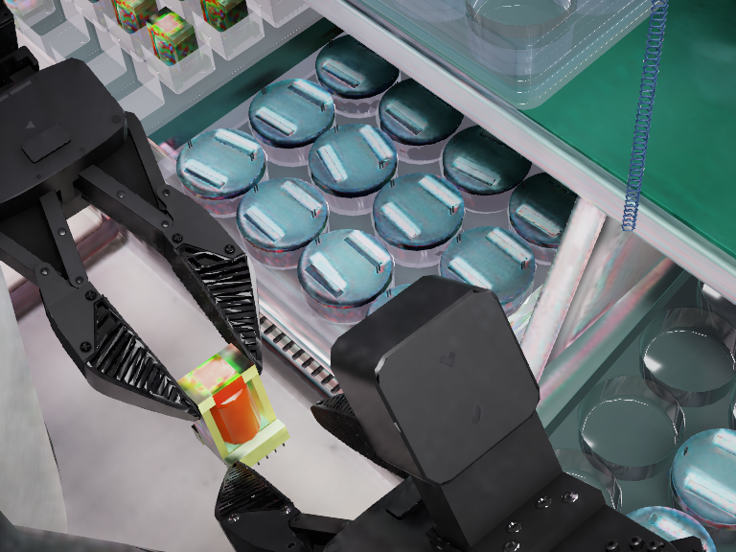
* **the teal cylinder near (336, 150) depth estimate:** 37.5 inches
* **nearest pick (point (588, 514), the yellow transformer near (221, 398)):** point (588, 514)
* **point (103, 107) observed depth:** 25.3 inches
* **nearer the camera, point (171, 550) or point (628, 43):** point (628, 43)
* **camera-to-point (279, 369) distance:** 39.6 inches
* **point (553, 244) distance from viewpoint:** 35.4 inches
